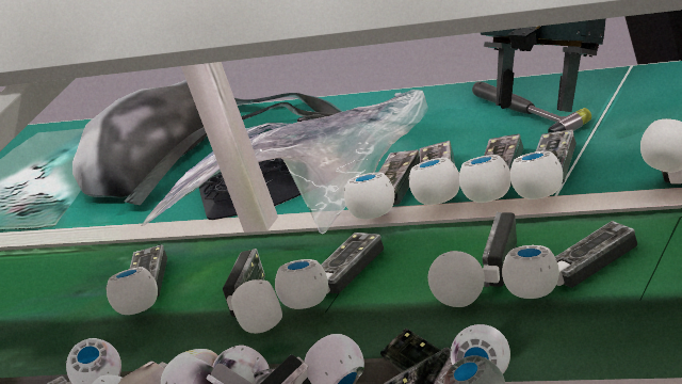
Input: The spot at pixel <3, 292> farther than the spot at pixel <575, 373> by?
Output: 0.61m
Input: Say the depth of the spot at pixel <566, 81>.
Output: 2.36m
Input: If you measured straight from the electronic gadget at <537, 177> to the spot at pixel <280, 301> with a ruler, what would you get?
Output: 0.35m
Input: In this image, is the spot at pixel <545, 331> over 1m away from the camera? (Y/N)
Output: Y
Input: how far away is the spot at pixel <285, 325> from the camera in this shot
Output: 2.40m
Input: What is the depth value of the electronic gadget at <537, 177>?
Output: 2.41m
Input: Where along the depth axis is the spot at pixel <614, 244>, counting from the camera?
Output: 2.29m
